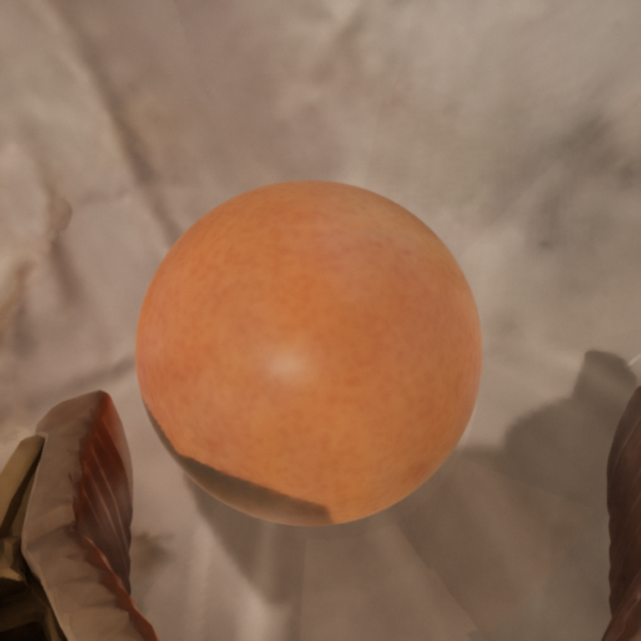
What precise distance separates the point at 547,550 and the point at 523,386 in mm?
51

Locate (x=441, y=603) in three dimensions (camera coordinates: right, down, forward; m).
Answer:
(0.038, 0.089, 0.192)

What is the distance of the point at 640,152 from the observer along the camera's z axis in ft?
0.579

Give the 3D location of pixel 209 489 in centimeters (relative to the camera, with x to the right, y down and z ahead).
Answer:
(-2.5, 3.8, 13.6)

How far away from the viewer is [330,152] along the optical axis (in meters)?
0.188

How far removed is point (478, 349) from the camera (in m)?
0.137

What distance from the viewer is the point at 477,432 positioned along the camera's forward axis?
20.1 centimetres

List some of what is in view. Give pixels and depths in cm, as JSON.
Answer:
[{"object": "orange", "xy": [333, 330], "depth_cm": 11.5}]

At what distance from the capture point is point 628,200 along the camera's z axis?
181mm

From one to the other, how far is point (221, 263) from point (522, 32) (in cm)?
11.4

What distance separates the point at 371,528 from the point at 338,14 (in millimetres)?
156

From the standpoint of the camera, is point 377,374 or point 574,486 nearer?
point 377,374

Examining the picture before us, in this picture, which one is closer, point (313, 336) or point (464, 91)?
point (313, 336)

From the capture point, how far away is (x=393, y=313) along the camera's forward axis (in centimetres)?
11.9

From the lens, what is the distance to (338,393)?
0.115m

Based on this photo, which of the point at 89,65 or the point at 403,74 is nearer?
the point at 89,65

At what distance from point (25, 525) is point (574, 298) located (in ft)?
0.540

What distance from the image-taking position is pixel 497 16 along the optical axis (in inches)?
6.63
